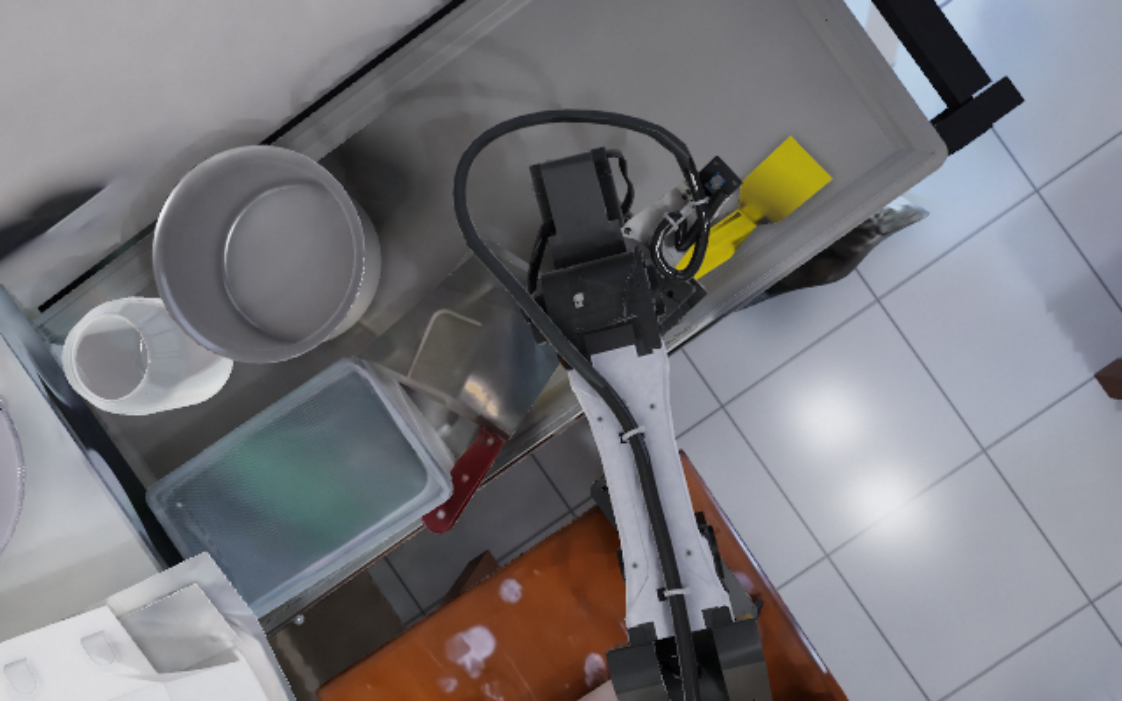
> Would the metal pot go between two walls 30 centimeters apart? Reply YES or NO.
YES
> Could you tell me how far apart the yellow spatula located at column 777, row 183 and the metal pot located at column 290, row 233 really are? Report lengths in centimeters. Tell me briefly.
approx 47.4 centimeters
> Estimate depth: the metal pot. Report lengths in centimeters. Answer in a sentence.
It's 109.8 centimeters away.
